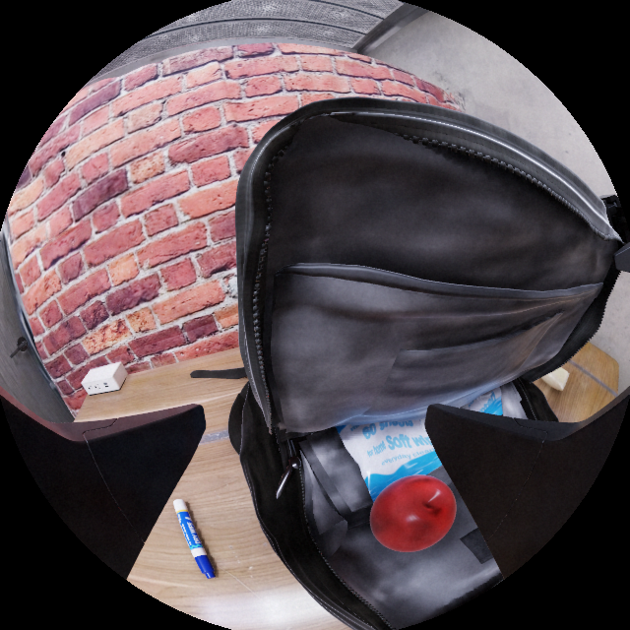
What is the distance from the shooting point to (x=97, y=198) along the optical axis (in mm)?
288

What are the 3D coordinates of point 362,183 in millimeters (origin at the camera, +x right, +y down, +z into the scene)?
(15, -41, 61)

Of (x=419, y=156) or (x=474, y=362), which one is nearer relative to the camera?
(x=419, y=156)

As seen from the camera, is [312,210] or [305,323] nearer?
[312,210]

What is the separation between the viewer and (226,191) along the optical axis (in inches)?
16.49

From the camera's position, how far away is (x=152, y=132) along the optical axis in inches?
11.45

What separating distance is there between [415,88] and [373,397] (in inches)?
34.34

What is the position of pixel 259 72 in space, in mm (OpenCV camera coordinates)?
(-135, -589, 300)

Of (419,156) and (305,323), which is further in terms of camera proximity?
(305,323)

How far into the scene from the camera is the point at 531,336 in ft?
0.342

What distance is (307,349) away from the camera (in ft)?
0.323

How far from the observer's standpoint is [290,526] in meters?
0.124

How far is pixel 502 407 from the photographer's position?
197 mm

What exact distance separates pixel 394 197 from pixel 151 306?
584mm

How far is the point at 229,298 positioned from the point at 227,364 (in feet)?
0.520

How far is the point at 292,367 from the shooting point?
0.347ft

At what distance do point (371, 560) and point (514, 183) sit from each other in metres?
0.293
